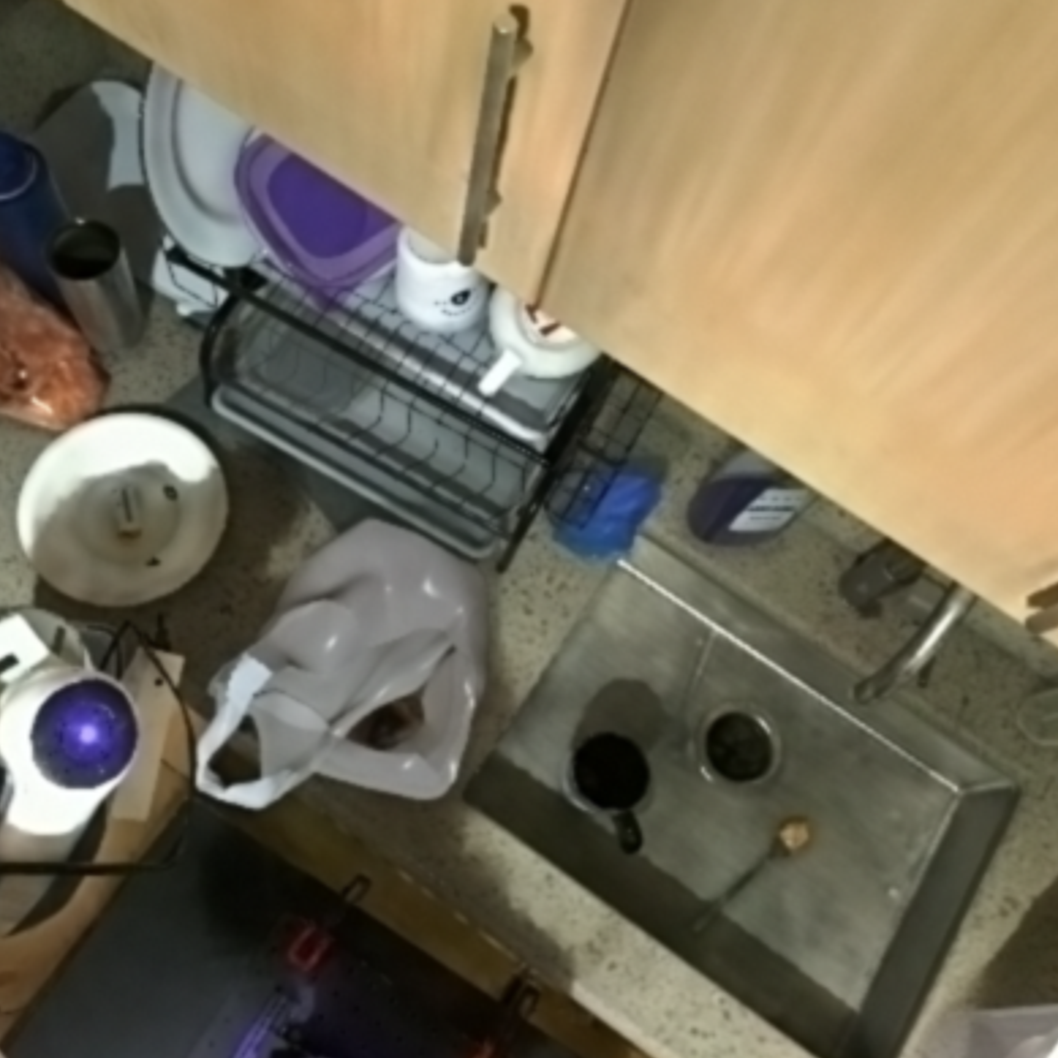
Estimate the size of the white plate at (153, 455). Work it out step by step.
Real span ≈ 23.1 cm
Opposite edges: (16, 509), (228, 509)
Span in the image = 228 - 16 = 212 px
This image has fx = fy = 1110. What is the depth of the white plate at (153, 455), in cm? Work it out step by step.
Distance from the camera = focal length * real span / span in the image = 1110 * 23.1 / 212 = 120.9 cm
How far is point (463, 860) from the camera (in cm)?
117.2
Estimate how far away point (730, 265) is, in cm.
59.6
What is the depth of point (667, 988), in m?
1.14
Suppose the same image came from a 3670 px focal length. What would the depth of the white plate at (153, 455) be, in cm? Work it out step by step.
Distance from the camera = focal length * real span / span in the image = 3670 * 23.1 / 212 = 399.9 cm
